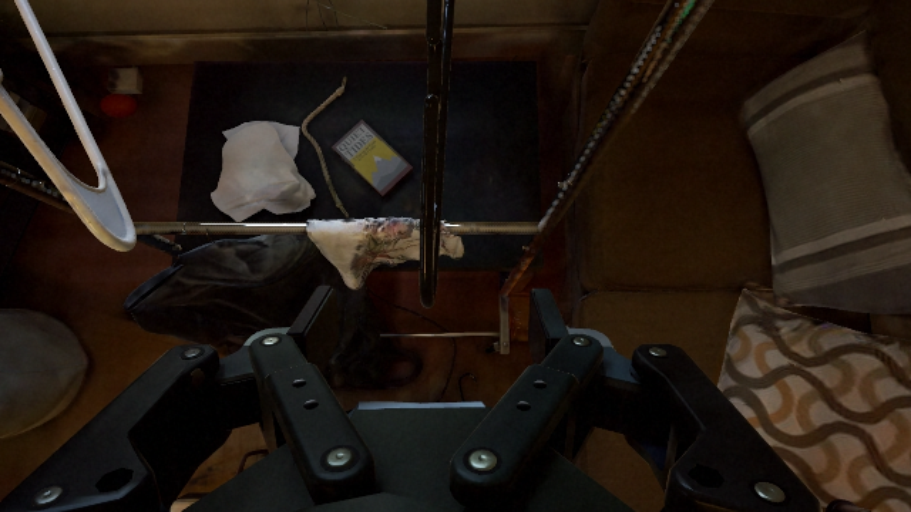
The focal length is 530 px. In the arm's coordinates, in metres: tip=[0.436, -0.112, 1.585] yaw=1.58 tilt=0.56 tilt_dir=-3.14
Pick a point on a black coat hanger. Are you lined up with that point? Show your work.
Black coat hanger: pixel (429, 256)
Going straight down, the gripper lands at: (452, 360)
Gap right in the image ~ -0.005 m
Gap up in the image ~ 0.029 m
Image right, in the arm's axes = (cos(yaw), sin(yaw)) = (cos(1.58), sin(1.58)) = (-0.009, 1.000)
Image up, in the arm's axes = (-sin(yaw), cos(yaw)) = (-1.000, -0.009)
Move = gap right * image right + gap up * image up = -0.005 * (-0.009, 1.000) + 0.029 * (-1.000, -0.009) = (-0.029, -0.005) m
New position = tip + move = (0.436, -0.112) + (-0.029, -0.005) = (0.407, -0.117) m
Length of the move = sqrt((-0.029)**2 + (-0.005)**2) = 0.029 m
Lined up (within 0.02 m)? 0.029 >= 0.02, so no
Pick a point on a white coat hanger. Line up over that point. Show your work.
White coat hanger: pixel (90, 208)
Going straight down, the gripper lands at: (452, 360)
Gap right in the image ~ -0.180 m
Gap up in the image ~ 0.058 m
Image right, in the arm's axes = (cos(yaw), sin(yaw)) = (cos(1.58), sin(1.58)) = (-0.009, 1.000)
Image up, in the arm's axes = (-sin(yaw), cos(yaw)) = (-1.000, -0.009)
Move = gap right * image right + gap up * image up = -0.180 * (-0.009, 1.000) + 0.058 * (-1.000, -0.009) = (-0.056, -0.181) m
New position = tip + move = (0.436, -0.112) + (-0.056, -0.181) = (0.380, -0.293) m
Length of the move = sqrt((-0.056)**2 + (-0.181)**2) = 0.189 m
Lined up to begin with (within 0.02 m)? 0.189 >= 0.02, so no
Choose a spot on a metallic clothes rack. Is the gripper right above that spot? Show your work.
Metallic clothes rack: pixel (619, 111)
Going straight down, the gripper lands at: (452, 360)
Gap right in the image ~ 0.153 m
Gap up in the image ~ 0.197 m
Image right, in the arm's axes = (cos(yaw), sin(yaw)) = (cos(1.58), sin(1.58)) = (-0.009, 1.000)
Image up, in the arm's axes = (-sin(yaw), cos(yaw)) = (-1.000, -0.009)
Move = gap right * image right + gap up * image up = 0.153 * (-0.009, 1.000) + 0.197 * (-1.000, -0.009) = (-0.198, 0.151) m
New position = tip + move = (0.436, -0.112) + (-0.198, 0.151) = (0.238, 0.039) m
Length of the move = sqrt((-0.198)**2 + 0.151**2) = 0.249 m
Lined up (within 0.02 m)? 0.249 >= 0.02, so no
